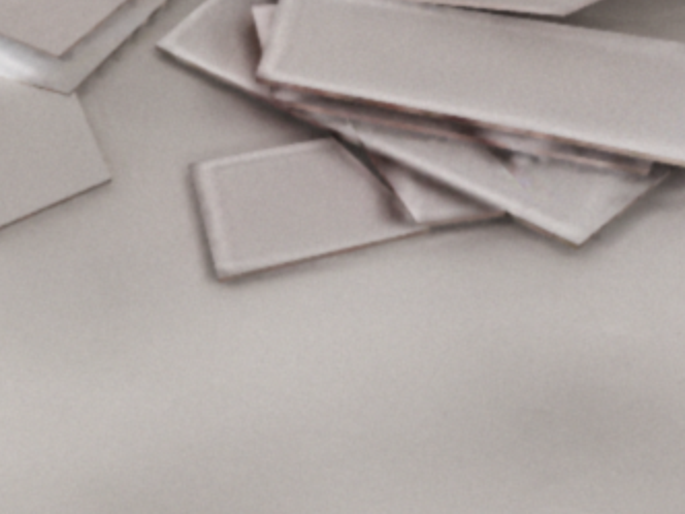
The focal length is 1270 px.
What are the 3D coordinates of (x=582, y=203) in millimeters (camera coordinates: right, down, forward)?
(97, -22, 524)

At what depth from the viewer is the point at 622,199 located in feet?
1.722

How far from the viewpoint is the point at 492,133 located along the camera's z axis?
0.537 m

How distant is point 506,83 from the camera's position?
54.6 centimetres

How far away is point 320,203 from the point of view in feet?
1.723

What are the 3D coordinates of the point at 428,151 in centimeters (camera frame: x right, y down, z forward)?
(3.6, -4.4, 53.9)

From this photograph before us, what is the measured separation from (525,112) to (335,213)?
9.0 cm

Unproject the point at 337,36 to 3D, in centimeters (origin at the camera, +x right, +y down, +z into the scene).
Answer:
(-0.3, -9.6, 56.2)

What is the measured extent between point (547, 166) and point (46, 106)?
0.717 feet

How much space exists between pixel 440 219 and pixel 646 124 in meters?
0.095

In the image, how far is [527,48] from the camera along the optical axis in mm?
558

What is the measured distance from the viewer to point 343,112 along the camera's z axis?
1.784 feet

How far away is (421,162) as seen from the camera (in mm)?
536

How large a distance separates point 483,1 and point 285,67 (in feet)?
0.296

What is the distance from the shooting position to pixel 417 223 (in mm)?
518

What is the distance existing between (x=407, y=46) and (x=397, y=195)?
2.86 inches

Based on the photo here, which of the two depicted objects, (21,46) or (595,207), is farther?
(21,46)

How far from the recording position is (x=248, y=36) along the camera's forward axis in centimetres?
58.0

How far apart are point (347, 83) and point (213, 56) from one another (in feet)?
0.222
